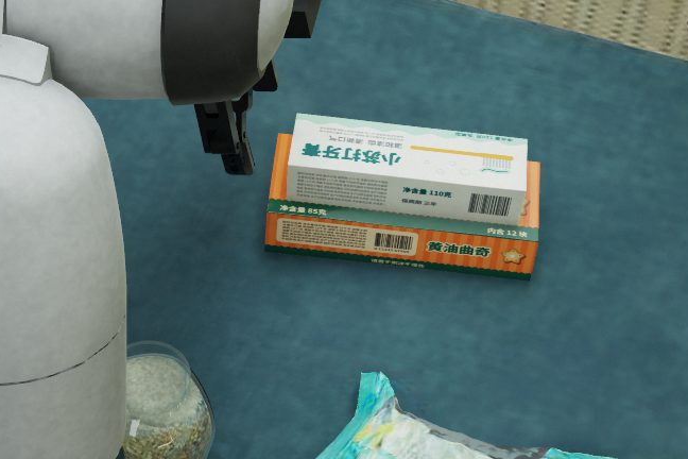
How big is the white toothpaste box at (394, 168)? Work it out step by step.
Real size ≈ 19.1 cm
Endpoints: (288, 156), (526, 183)
Size in the image = sqrt((526 - 288)^2 + (183 - 156)^2) = 240 px
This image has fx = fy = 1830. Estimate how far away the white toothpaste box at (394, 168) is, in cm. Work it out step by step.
Distance = focal length * real size / size in the image = 1830 * 19.1 / 240 = 145.6 cm
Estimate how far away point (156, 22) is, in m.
0.75
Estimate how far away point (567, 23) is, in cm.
221.4
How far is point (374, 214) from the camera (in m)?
1.48
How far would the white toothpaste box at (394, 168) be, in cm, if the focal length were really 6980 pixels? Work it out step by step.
Distance = focal length * real size / size in the image = 6980 * 19.1 / 240 = 555.5 cm
